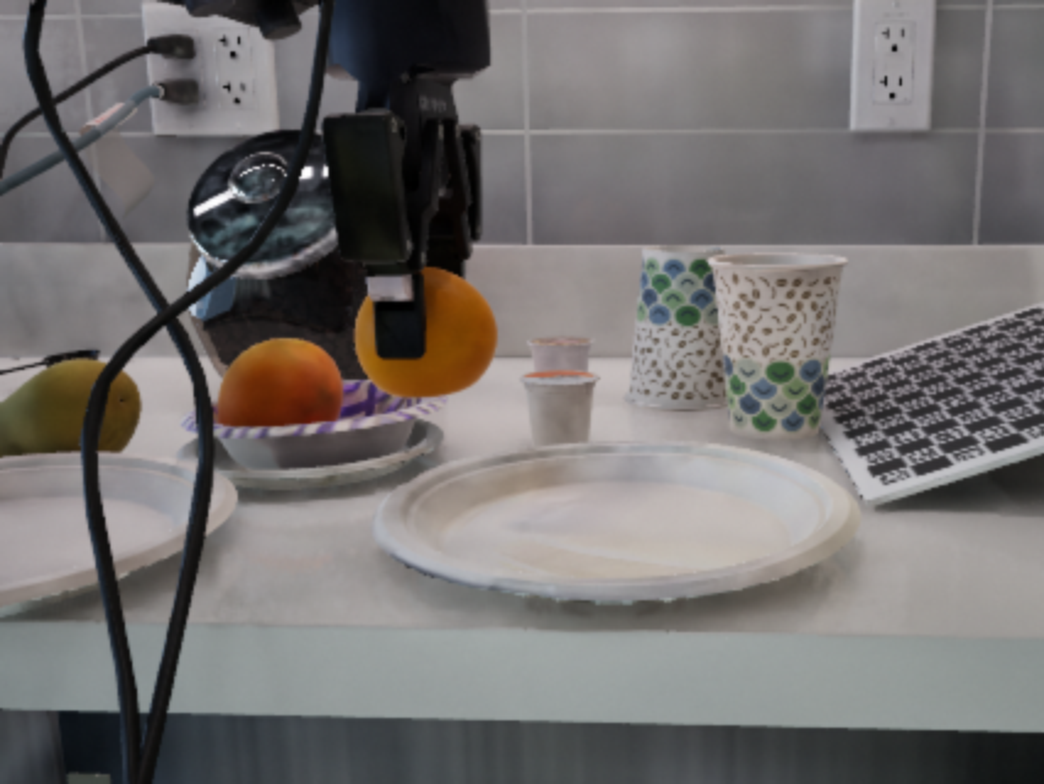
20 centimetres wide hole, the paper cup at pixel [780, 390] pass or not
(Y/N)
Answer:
Y.
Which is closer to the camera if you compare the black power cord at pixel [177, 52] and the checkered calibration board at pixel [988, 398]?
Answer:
The checkered calibration board.
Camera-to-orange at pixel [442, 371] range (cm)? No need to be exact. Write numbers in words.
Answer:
Forty-seven centimetres.
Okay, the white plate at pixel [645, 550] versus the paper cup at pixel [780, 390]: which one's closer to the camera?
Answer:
The white plate.
